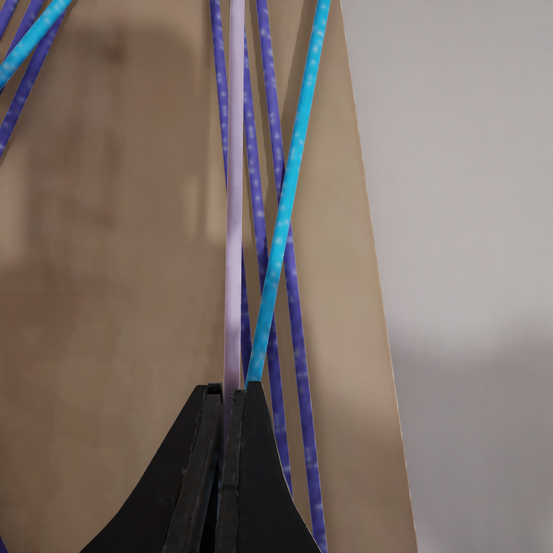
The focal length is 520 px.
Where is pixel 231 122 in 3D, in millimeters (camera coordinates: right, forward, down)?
(-11, 122, -36)

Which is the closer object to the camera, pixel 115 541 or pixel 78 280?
pixel 115 541

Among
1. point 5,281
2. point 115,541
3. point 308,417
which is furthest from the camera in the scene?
point 5,281

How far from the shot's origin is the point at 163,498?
0.241ft

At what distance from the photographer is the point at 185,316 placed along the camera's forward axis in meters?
0.165

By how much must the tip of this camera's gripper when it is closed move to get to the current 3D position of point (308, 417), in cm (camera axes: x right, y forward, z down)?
(1.8, 3.9, 1.3)

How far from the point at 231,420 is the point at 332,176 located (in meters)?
0.101

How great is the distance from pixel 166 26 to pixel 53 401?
5.14 inches

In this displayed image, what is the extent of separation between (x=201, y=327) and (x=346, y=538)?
0.076 m

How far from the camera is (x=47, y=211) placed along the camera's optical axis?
6.77 inches

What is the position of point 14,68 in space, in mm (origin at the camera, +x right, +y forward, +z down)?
(-83, 166, -66)

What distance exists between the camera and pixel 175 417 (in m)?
0.160

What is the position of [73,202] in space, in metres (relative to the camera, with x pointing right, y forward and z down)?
(-0.067, 0.172, -0.024)

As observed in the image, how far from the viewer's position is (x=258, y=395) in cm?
10.0

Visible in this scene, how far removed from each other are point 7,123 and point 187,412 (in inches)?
4.83

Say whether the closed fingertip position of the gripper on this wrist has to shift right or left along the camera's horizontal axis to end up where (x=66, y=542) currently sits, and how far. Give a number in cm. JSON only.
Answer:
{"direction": "left", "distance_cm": 5.3}

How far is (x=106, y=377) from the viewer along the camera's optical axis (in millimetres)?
163

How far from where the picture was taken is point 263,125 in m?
0.174

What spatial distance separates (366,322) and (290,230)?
0.037m

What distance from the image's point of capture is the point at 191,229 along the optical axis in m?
0.169

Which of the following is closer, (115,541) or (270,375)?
(115,541)

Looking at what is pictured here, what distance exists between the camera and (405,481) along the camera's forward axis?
0.508ft

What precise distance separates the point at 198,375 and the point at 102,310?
37 millimetres

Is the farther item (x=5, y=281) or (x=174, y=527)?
(x=5, y=281)

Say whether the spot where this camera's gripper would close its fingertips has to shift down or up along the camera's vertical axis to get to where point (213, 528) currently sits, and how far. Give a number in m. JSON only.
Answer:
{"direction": "down", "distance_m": 0.019}

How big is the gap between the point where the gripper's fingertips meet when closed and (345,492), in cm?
6.6

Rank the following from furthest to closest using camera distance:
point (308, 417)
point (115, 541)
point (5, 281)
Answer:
point (5, 281) → point (308, 417) → point (115, 541)
